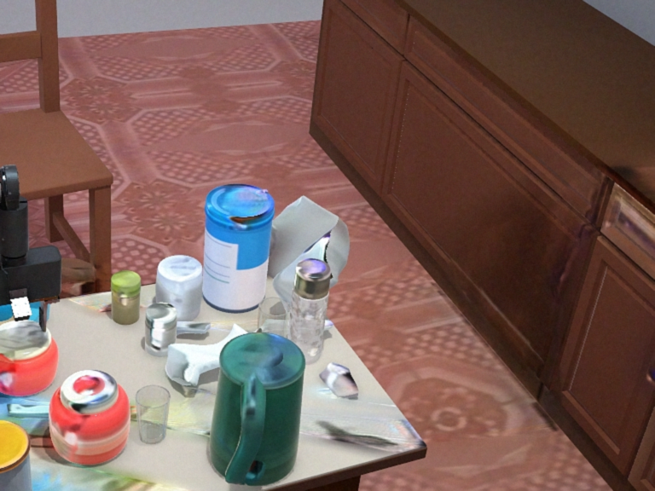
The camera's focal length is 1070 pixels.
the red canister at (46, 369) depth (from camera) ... 1.84 metres.
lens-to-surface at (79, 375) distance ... 1.74 metres.
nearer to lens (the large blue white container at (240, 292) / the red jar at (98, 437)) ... The red jar.
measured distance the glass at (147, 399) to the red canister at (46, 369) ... 0.19 metres.
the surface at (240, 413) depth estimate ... 1.60 metres.
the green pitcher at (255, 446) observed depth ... 1.61 metres.
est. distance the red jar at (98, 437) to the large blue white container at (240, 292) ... 0.48 metres.
